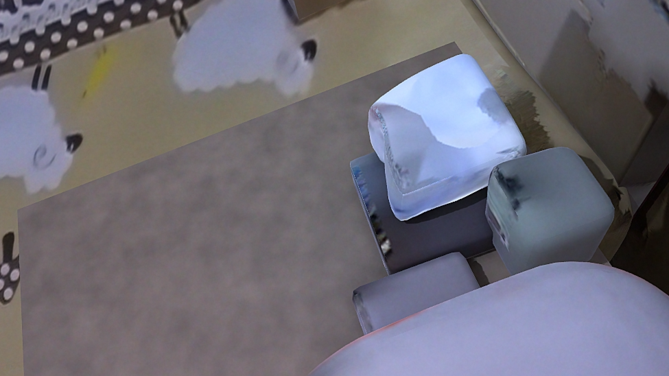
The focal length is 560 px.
Q: Need depth of the point at [458, 348] from the camera. Use a full sentence.
A: Seen from the camera, the point at [458, 348] lies at a depth of 359 mm.
Q: Which has the larger depth value, the point at [92, 62] or the point at [334, 258]? Use a full sentence.
A: Between the point at [92, 62] and the point at [334, 258], the greater distance from the camera belongs to the point at [92, 62].
Q: How far from the camera would you say the point at [228, 196] is? Use a full sentence.
A: The point at [228, 196] lies at roughly 675 mm from the camera.
Q: how far is the point at [334, 258] from the point at [636, 175] in real life
Use a full sentence.
A: The Euclidean distance from the point at [636, 175] to the point at [334, 258] measures 518 mm.
Q: What is the Euclidean distance between the point at [635, 109] and the point at [92, 62]? Use a full sentence.
A: Going straight from the point at [635, 109] to the point at [92, 62] covers 1060 mm.
